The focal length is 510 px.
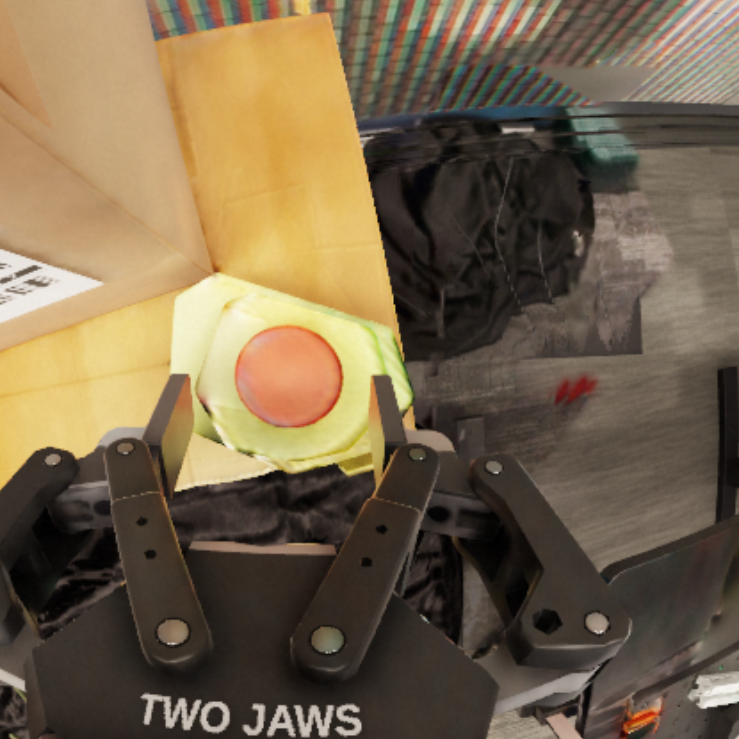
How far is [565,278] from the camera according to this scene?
1.245 m

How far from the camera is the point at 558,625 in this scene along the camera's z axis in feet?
0.276

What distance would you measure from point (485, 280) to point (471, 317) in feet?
0.315

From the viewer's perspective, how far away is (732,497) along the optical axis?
1329mm

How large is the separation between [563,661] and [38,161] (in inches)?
5.66

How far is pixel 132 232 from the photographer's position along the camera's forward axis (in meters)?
0.153

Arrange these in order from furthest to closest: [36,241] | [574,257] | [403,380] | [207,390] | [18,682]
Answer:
[574,257] > [403,380] > [207,390] > [36,241] > [18,682]

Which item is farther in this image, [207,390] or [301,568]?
[207,390]

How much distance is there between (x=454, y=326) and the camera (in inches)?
47.82

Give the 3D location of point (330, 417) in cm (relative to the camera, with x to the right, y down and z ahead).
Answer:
(-1.6, 2.0, 21.6)

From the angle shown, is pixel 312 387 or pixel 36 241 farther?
pixel 312 387

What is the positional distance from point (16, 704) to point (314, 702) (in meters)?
0.383

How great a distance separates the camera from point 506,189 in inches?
48.08

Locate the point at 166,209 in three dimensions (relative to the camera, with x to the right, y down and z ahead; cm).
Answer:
(-8.2, -6.4, 18.8)

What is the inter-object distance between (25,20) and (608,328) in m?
1.373

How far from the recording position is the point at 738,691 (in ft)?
1.195

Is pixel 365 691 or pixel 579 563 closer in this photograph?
pixel 365 691

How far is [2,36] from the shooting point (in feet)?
0.201

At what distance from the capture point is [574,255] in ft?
4.075

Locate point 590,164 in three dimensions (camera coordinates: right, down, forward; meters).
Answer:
(0.626, -0.543, 1.245)

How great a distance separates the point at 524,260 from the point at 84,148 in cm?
124.0

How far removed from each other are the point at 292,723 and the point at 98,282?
0.188m

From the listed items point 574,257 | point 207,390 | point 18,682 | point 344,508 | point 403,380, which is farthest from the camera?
point 574,257
